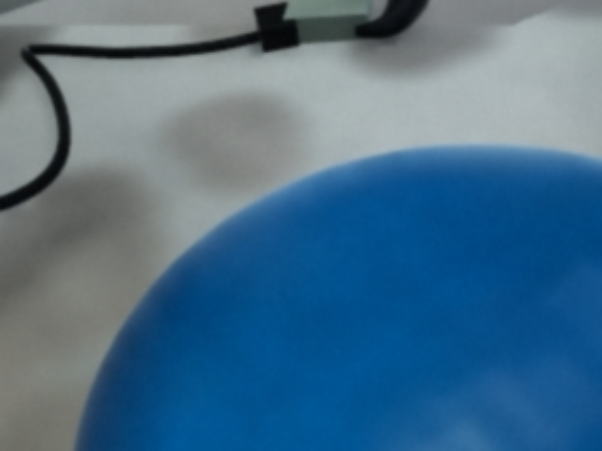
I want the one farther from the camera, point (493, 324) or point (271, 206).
Point (271, 206)
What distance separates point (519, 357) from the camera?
5.5 inches
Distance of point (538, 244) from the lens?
6.3 inches
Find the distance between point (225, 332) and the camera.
6.3 inches
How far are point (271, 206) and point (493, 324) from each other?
2.6 inches
